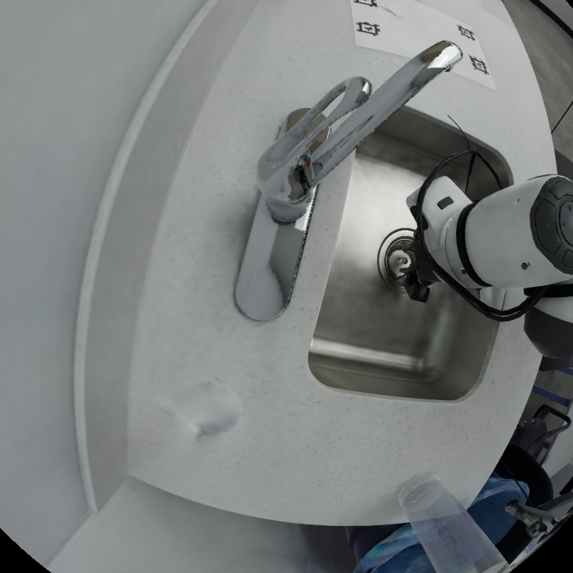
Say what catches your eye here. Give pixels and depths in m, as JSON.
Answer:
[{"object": "faucet spout", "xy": [348, 140], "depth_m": 0.198}, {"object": "faucet base plate", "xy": [282, 260], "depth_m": 0.268}, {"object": "faucet handle", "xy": [293, 190], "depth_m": 0.188}, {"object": "clear bottle", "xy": [424, 508], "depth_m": 0.236}, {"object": "white paper", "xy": [416, 23], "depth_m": 0.266}]

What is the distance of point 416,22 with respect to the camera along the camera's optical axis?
265 mm

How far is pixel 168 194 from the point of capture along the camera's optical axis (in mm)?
275

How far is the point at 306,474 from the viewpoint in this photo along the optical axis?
0.977 ft

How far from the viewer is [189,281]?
0.931 feet

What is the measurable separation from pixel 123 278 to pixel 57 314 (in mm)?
83

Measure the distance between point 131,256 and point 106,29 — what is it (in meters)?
0.211

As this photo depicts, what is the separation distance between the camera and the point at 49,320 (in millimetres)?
149

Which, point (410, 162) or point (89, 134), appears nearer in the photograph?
point (89, 134)

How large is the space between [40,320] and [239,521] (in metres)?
0.616

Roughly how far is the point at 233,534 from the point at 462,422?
0.511m

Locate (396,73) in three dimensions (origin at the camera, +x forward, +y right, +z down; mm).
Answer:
(157, 94, -173)

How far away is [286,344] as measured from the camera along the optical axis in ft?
0.947

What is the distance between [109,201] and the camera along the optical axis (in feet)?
0.588

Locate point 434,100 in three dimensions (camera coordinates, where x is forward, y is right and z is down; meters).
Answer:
(0.276, 0.219, -0.262)

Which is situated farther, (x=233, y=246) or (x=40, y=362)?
(x=233, y=246)

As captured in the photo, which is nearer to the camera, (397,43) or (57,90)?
(57,90)

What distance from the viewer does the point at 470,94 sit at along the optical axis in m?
0.276
